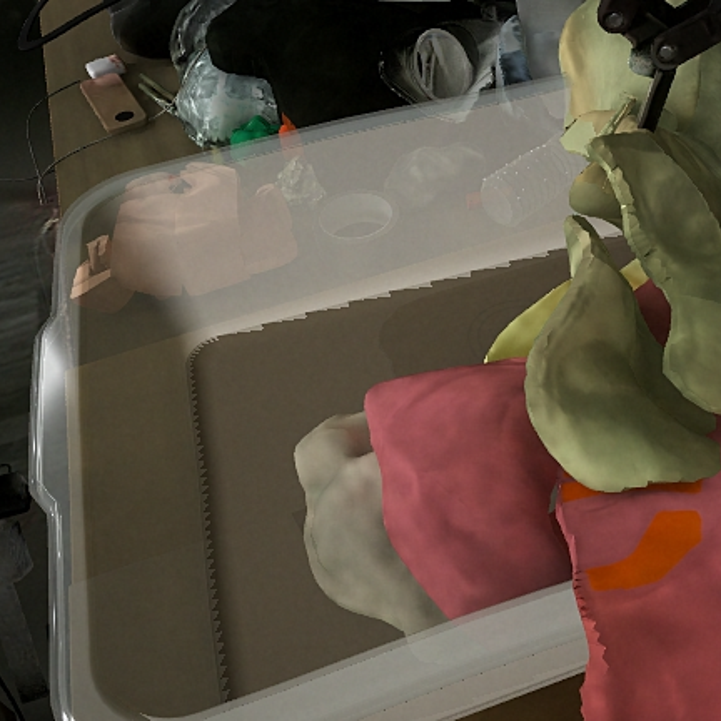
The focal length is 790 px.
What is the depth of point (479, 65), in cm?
103.5
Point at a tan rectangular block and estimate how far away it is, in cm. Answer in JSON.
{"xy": [121, 114], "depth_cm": 106.5}
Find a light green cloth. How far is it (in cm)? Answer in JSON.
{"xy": [680, 189], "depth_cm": 28.4}
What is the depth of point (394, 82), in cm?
88.8
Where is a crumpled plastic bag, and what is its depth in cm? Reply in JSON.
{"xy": [221, 102], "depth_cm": 97.1}
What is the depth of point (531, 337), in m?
0.323
